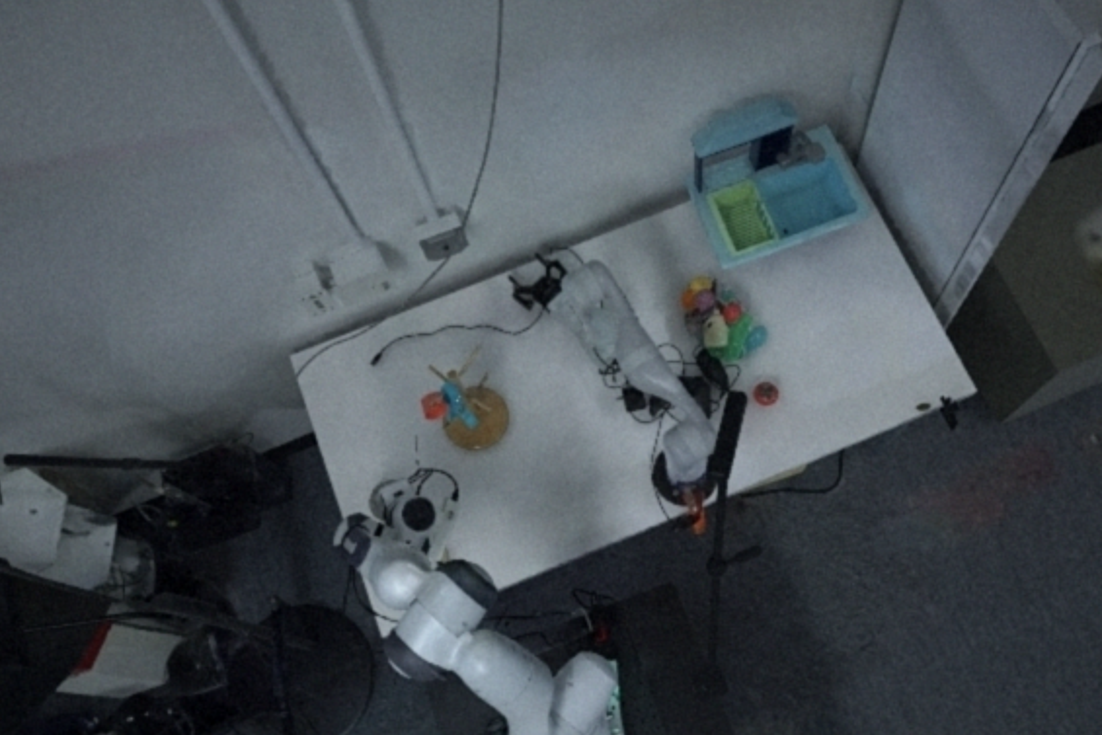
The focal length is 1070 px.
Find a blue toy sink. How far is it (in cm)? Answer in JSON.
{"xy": [822, 203], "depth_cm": 279.0}
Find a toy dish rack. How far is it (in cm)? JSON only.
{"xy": [738, 193], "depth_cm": 272.4}
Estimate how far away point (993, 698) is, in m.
3.088
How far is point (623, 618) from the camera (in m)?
2.390
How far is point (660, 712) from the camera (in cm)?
232.6
